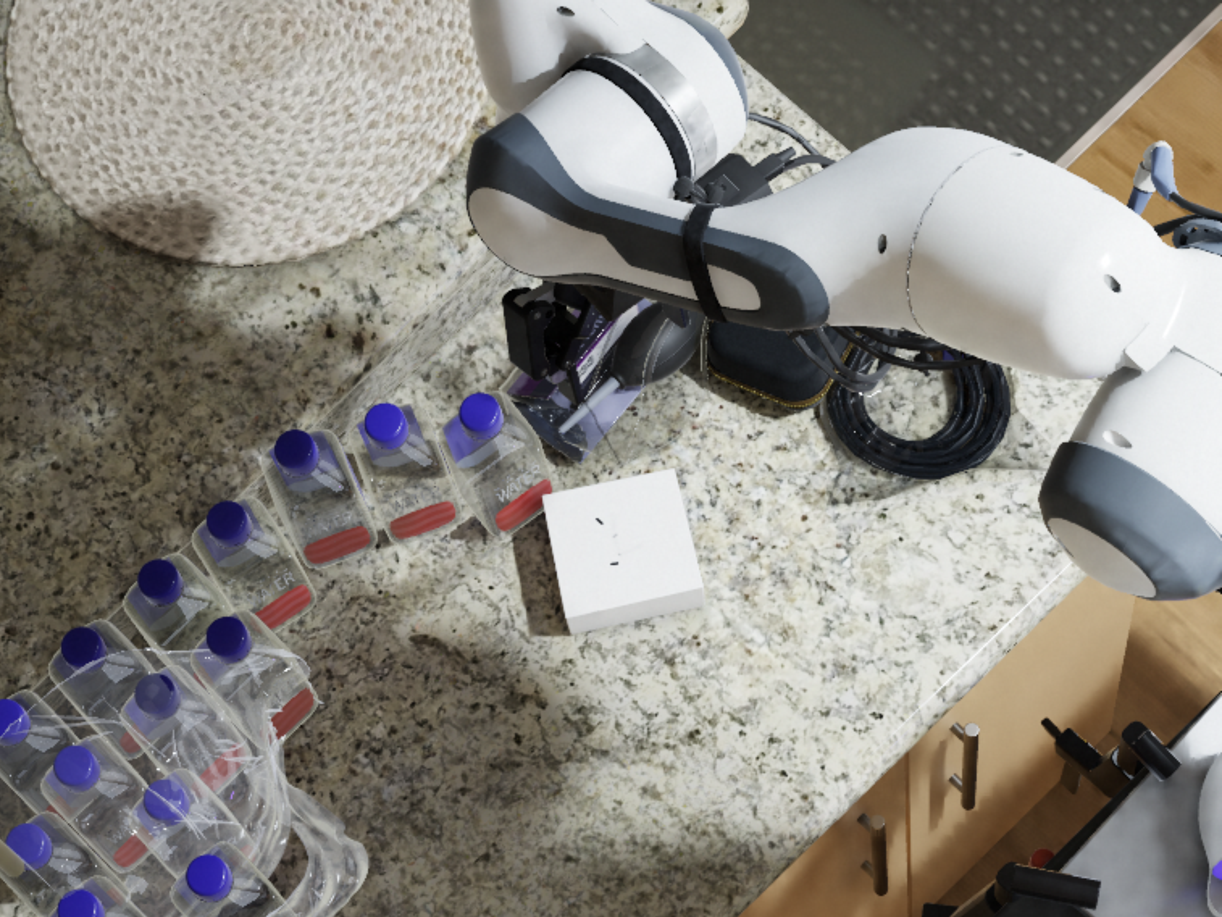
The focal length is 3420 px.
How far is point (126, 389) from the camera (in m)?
2.578
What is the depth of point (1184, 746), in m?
2.409
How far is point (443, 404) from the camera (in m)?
2.662
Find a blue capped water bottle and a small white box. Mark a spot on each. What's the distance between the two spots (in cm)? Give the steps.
Blue capped water bottle: pixel (330, 523), depth ≈ 254.6 cm
Small white box: pixel (631, 538), depth ≈ 255.7 cm
Difference across the image ≈ 22.6 cm
Depth difference = 255.7 - 254.6 = 1.1 cm
Total distance = sqrt(difference across the image^2 + depth difference^2) = sqrt(22.6^2 + 1.1^2) = 22.6 cm
